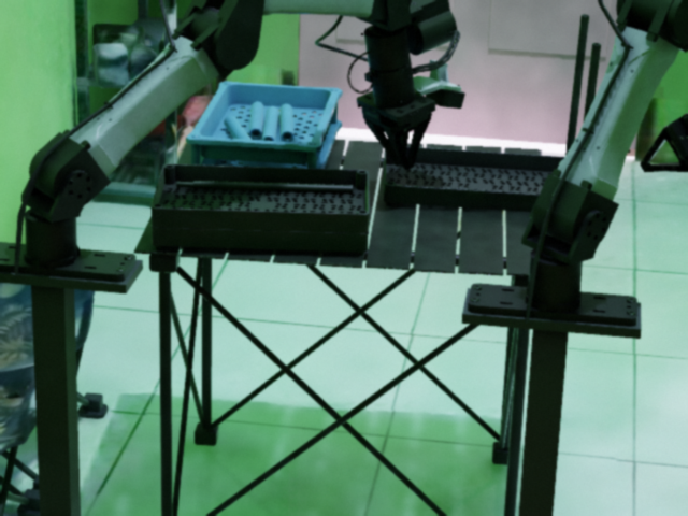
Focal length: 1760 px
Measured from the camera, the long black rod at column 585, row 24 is 2.49 metres away.
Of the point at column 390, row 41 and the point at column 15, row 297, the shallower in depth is the point at column 390, row 41.
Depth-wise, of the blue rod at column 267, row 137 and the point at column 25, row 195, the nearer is the point at column 25, row 195.
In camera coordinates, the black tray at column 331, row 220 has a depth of 2.25 metres.
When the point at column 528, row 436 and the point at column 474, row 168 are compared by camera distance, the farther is the point at column 474, row 168.
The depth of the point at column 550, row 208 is 2.06 metres.
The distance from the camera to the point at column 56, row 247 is 2.15 metres.
